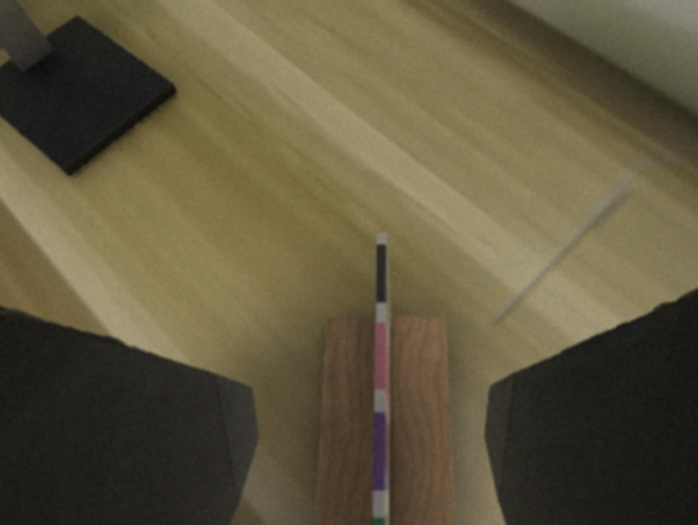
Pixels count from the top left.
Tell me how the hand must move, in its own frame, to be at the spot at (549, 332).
7.7 cm right; 6.6 cm down; 12.9 cm forward.
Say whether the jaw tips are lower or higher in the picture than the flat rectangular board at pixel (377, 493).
Higher.
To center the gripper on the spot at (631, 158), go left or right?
Right.
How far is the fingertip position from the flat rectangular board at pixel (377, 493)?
5.4 cm.
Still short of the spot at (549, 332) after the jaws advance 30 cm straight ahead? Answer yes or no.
No.
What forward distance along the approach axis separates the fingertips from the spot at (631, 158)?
19.9 cm.
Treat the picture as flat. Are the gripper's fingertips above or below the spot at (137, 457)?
Above.
